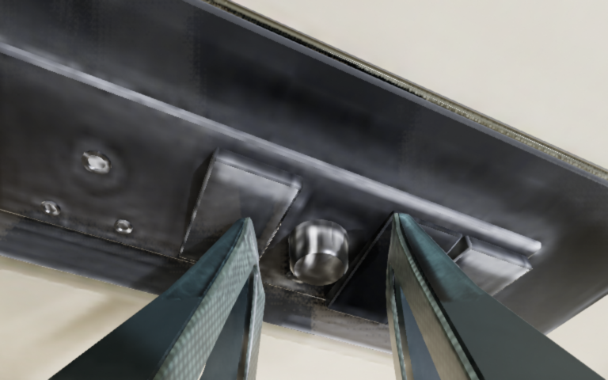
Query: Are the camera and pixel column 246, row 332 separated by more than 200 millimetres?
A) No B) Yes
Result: A
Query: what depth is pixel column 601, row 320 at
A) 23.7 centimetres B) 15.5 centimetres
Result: B
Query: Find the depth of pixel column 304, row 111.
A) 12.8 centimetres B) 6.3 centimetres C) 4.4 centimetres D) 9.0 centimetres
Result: D
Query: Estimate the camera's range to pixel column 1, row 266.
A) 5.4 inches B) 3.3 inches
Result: A
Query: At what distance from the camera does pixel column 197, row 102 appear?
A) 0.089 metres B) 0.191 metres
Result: A
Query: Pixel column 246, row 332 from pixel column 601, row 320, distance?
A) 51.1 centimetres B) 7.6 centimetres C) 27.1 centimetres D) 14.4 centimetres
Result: D
